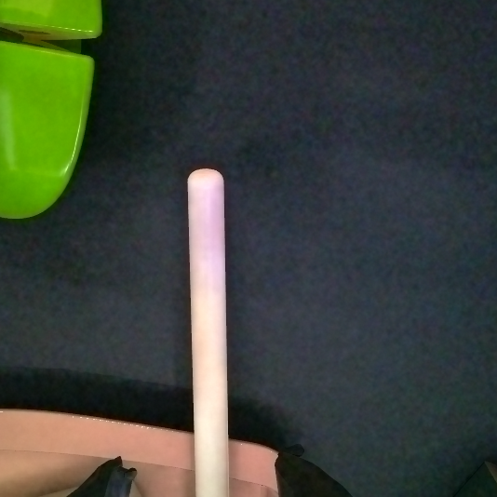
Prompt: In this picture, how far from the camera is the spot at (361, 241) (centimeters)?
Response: 11.7 centimetres.

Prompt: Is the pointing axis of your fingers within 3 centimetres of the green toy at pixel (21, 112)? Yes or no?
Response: No.

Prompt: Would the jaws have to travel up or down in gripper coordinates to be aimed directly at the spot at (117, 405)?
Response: Down.

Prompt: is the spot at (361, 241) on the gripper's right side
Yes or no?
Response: Yes.

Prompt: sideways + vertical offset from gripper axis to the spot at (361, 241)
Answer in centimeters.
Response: Right by 3.7 centimetres, then up by 2.9 centimetres.

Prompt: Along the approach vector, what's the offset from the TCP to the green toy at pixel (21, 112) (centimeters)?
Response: 1.1 centimetres.

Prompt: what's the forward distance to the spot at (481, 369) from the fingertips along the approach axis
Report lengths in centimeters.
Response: 4.1 centimetres.

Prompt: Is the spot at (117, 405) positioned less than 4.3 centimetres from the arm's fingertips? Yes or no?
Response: No.

